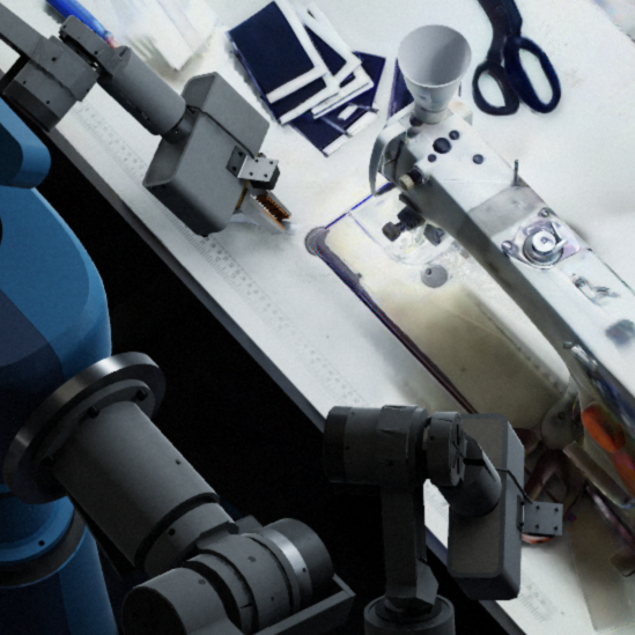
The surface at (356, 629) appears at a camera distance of 4.05 metres.
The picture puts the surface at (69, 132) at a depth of 3.51 metres.
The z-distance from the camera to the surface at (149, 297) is 4.23 metres.
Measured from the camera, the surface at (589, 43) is 3.55 metres away.
